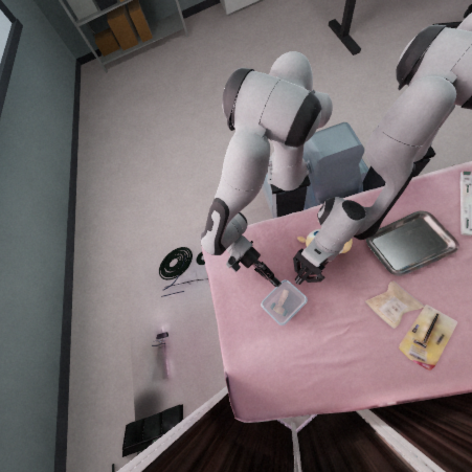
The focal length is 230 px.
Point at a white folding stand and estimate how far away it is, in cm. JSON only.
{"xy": [470, 181], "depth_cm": 88.8}
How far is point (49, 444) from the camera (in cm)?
149.5
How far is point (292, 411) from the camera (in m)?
0.766
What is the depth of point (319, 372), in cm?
78.9
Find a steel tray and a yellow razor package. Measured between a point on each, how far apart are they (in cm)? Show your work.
Steel tray: pixel (413, 251), depth ≈ 85.5 cm
Yellow razor package: pixel (434, 333), depth ≈ 75.5 cm
Difference across the image ≈ 26.5 cm
Depth difference = 85.5 − 75.5 = 10.0 cm
Distance = √(difference across the image² + depth difference²) = √(26.5² + 10.0²) = 28.3 cm
